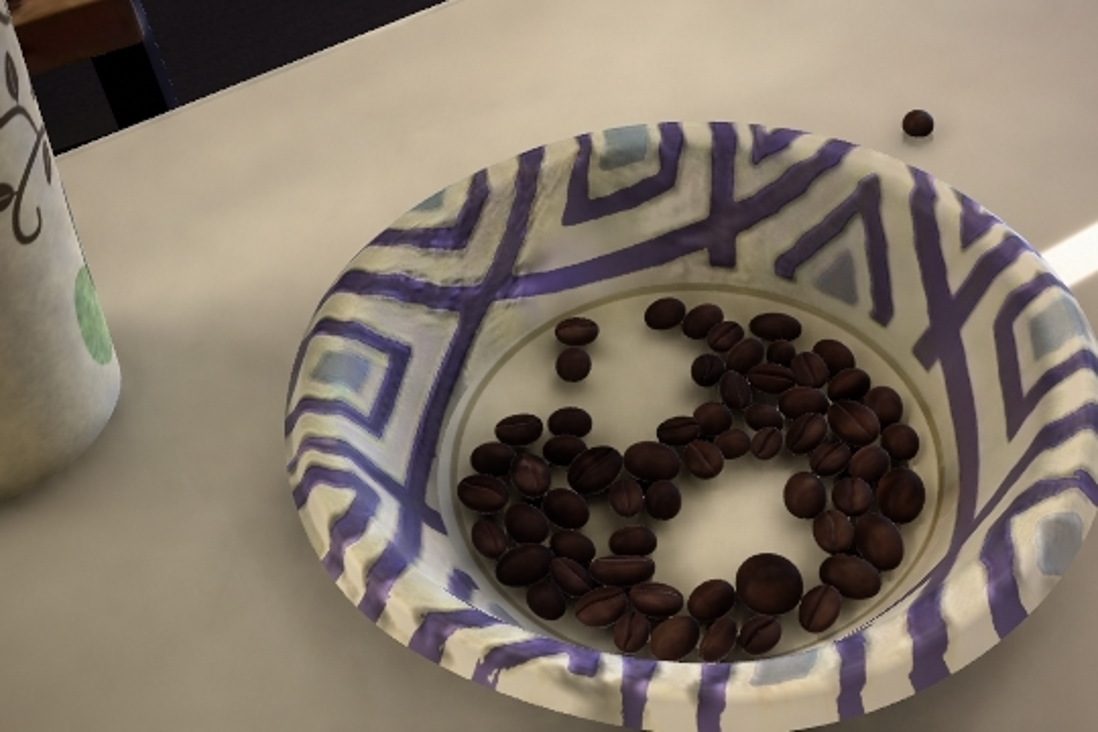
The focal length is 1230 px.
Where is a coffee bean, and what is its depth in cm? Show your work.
Location: (519, 570)
Edge pixels: (496, 579), (551, 552)
Size in the image = √((551 − 496)² + (579 − 552)²) = 61 px
Physical size ≈ 1.2 cm
Distance from the camera = focal length × physical size ÷ size in the image = 1230 × 1.2 ÷ 61 = 24.2 cm
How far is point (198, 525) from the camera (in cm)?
25.9
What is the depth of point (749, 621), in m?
0.222
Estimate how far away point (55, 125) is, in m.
1.747
